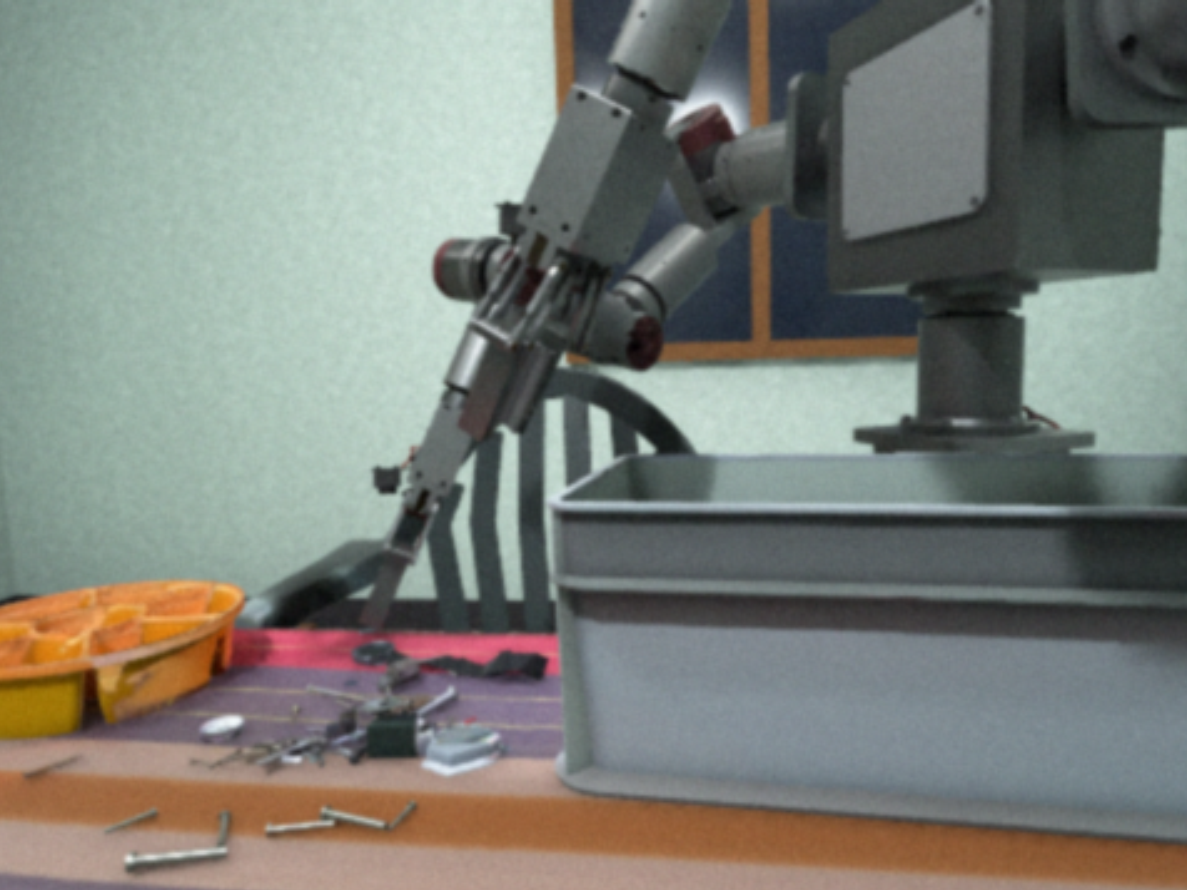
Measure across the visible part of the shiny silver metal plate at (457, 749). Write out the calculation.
Real size ≈ 4.6 cm
Opposite edges: (426, 758), (500, 737)
Apparent size = √((500 − 426)² + (758 − 737)²) = 77 px
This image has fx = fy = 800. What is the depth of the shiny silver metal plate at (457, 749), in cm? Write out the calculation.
Distance = focal length × real size / apparent size = 800 × 4.6 / 77 = 47.8 cm
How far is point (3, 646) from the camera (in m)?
0.58
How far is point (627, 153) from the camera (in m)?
0.44
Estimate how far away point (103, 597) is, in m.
0.72
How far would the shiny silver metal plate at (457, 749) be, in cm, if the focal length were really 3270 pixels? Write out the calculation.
Distance = focal length × real size / apparent size = 3270 × 4.6 / 77 = 195.4 cm
